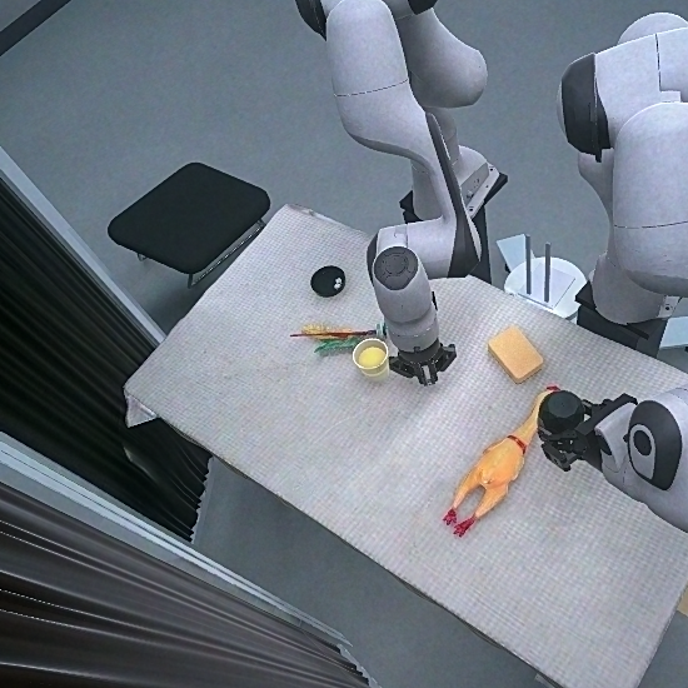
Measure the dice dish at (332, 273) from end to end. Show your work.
Real size: about 8.1 cm
Endpoints: (311, 287), (344, 276)
Apparent size = sqrt((344 - 311)^2 + (287 - 276)^2) = 35 px
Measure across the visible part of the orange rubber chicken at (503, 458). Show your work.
Real size: about 7.3 cm
Endpoints: (487, 447), (520, 470)
Apparent size = sqrt((520 - 487)^2 + (470 - 447)^2) = 40 px
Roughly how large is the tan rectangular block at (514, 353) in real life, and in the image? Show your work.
Real size: about 11.0 cm
Endpoints: (499, 334), (532, 375)
Apparent size = sqrt((532 - 499)^2 + (375 - 334)^2) = 53 px
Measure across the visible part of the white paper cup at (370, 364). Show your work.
Real size: about 8.6 cm
Endpoints: (370, 339), (370, 381)
Apparent size = 381 - 339 = 42 px
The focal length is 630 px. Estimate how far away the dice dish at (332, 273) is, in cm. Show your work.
Distance from the camera = focal length * real size / apparent size = 630 * 8.1 / 35 = 145.8 cm
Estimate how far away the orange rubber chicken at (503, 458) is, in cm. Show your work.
Distance from the camera = focal length * real size / apparent size = 630 * 7.3 / 40 = 115.0 cm
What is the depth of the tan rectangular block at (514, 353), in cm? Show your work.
Distance from the camera = focal length * real size / apparent size = 630 * 11.0 / 53 = 130.8 cm
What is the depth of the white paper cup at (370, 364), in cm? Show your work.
Distance from the camera = focal length * real size / apparent size = 630 * 8.6 / 42 = 129.0 cm
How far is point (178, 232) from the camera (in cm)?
202.3
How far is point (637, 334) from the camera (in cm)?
127.0
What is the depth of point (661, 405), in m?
0.749
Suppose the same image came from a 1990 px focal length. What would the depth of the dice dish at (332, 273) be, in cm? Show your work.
Distance from the camera = focal length * real size / apparent size = 1990 * 8.1 / 35 = 460.5 cm
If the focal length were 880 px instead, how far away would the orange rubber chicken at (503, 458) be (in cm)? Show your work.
Distance from the camera = focal length * real size / apparent size = 880 * 7.3 / 40 = 160.6 cm
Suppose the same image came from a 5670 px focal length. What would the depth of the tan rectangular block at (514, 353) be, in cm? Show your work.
Distance from the camera = focal length * real size / apparent size = 5670 * 11.0 / 53 = 1176.8 cm
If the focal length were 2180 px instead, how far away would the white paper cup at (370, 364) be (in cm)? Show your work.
Distance from the camera = focal length * real size / apparent size = 2180 * 8.6 / 42 = 446.4 cm
